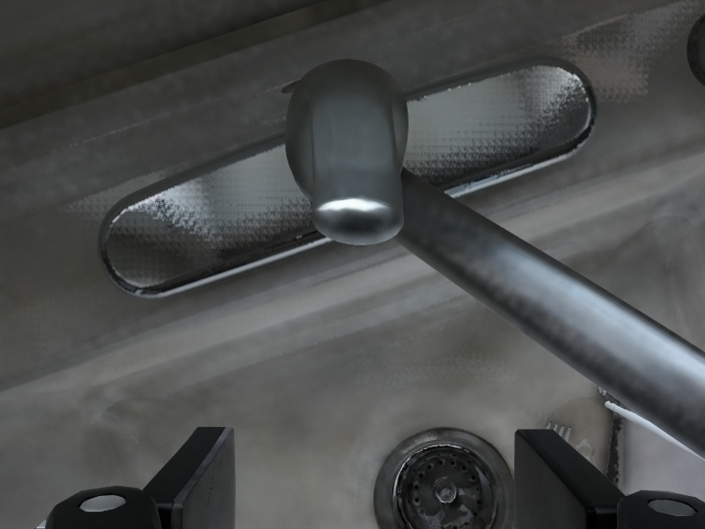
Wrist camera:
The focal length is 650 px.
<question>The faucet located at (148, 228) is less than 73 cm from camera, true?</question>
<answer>Yes.</answer>
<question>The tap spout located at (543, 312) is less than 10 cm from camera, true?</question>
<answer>No.</answer>
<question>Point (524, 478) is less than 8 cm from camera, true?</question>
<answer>No.</answer>
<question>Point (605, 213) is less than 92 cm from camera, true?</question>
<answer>Yes.</answer>
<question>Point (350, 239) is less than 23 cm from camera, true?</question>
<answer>Yes.</answer>
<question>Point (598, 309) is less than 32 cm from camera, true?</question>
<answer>Yes.</answer>
